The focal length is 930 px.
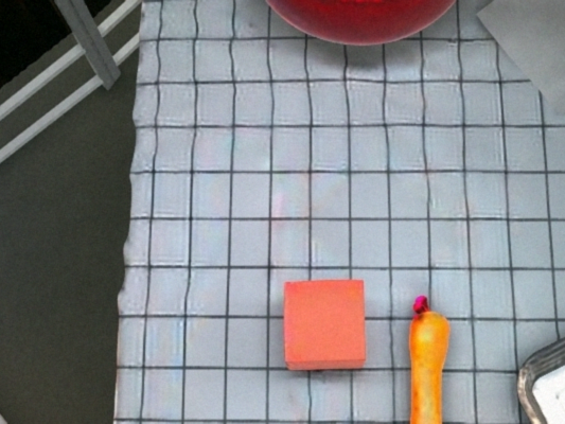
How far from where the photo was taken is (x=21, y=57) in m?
1.471

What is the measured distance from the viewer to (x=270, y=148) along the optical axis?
0.919 m

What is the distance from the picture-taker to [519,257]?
0.880m

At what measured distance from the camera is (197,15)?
37.81 inches

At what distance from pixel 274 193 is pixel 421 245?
0.150 metres

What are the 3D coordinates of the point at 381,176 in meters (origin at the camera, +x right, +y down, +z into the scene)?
(0.096, -0.034, 0.907)

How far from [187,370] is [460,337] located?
0.255 meters

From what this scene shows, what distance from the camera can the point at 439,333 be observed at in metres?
0.831

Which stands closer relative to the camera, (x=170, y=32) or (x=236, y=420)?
(x=236, y=420)

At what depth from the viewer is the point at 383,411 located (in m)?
0.848

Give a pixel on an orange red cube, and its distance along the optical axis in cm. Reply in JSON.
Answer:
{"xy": [339, 320], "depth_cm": 80.3}

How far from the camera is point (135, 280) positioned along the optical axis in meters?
0.890

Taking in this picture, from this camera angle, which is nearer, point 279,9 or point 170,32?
point 279,9

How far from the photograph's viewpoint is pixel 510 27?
938 millimetres

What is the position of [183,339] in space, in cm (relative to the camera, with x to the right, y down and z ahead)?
(-9.2, 12.0, 87.3)

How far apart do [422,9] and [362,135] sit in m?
0.138

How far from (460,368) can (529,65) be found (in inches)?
12.20

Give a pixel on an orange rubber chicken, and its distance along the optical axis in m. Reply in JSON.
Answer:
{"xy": [428, 329], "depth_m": 0.831}

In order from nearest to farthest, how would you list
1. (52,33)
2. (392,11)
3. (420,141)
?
(392,11)
(420,141)
(52,33)
